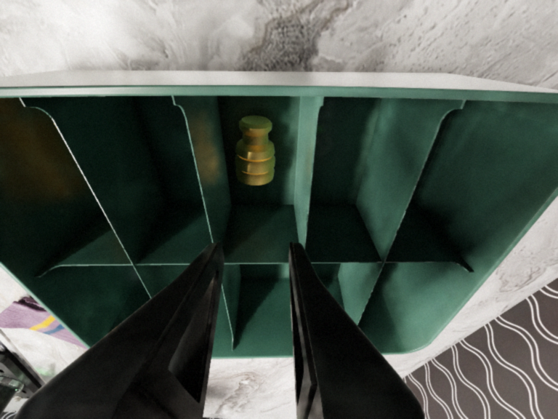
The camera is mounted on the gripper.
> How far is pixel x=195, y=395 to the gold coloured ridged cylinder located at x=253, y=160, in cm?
12.7 cm
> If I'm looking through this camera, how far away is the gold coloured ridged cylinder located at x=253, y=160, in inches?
Approximately 6.6 in.
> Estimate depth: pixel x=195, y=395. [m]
It's 0.095 m away.
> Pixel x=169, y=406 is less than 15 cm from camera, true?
yes
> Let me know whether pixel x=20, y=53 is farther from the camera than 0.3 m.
no
